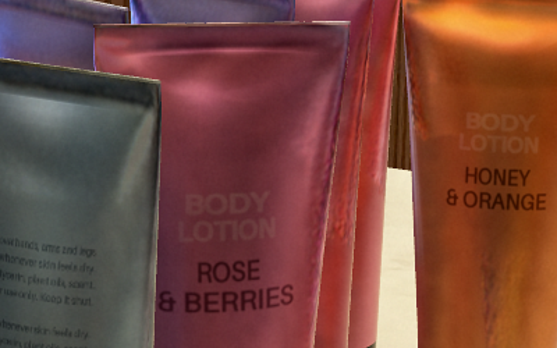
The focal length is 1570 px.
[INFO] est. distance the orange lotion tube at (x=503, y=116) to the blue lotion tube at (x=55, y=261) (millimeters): 211
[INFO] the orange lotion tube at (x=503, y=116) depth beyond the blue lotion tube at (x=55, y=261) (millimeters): 157
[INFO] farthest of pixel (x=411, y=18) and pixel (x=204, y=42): pixel (x=411, y=18)
